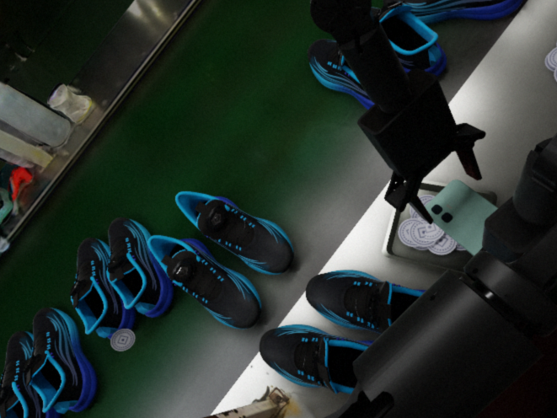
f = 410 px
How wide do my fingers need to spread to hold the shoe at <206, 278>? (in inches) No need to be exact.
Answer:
3 in
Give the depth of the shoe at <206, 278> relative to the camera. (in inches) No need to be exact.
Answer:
32 in
